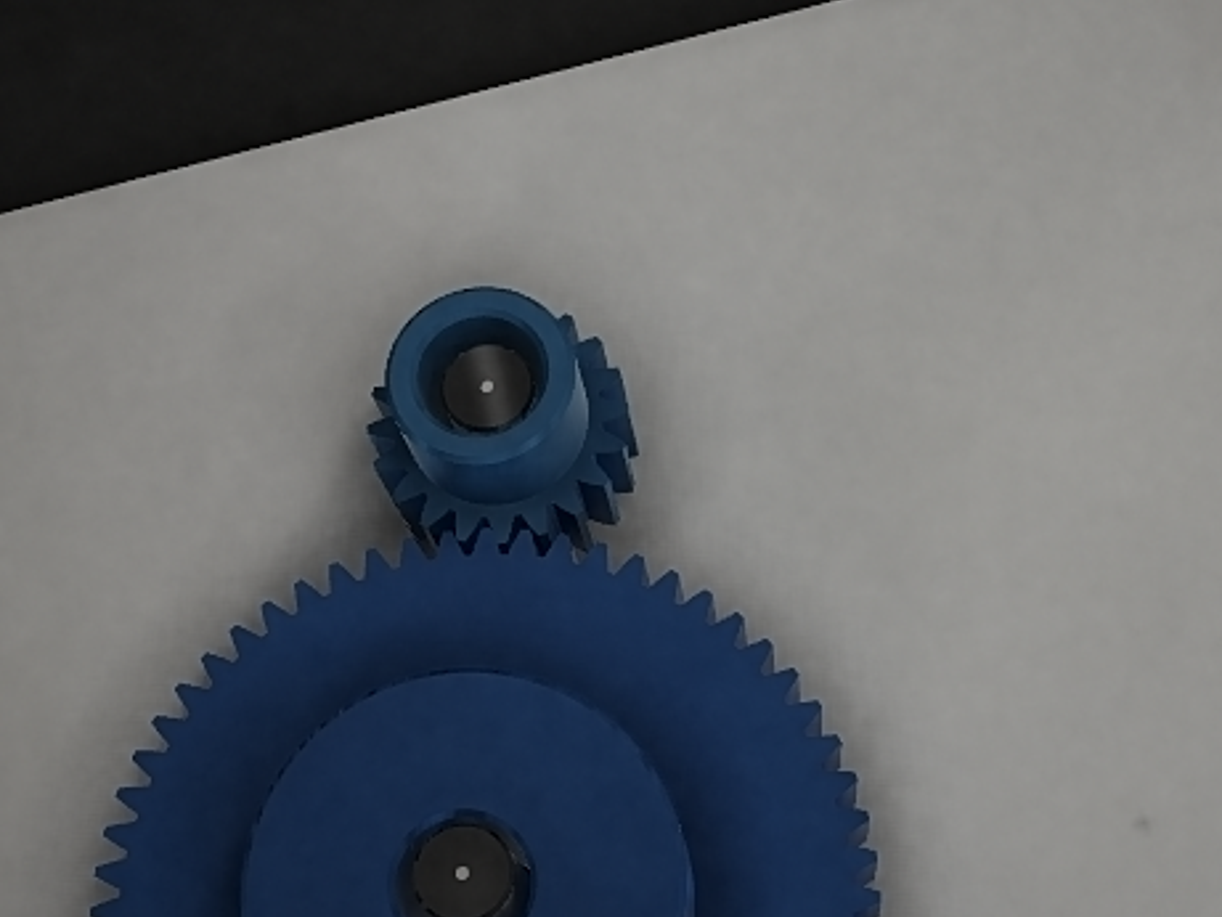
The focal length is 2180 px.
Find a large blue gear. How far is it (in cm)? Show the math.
Position in the image: (255, 897)
Endpoints: (90, 911), (880, 911)
Span in the image = 880 - 90 = 790 px
Actual span ≈ 6.3 cm
Distance = focal length · actual span / span in the image = 2180 · 6.3 / 790 = 17.4 cm
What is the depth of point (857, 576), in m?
0.190
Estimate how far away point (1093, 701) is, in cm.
18.5
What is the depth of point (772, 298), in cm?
19.8
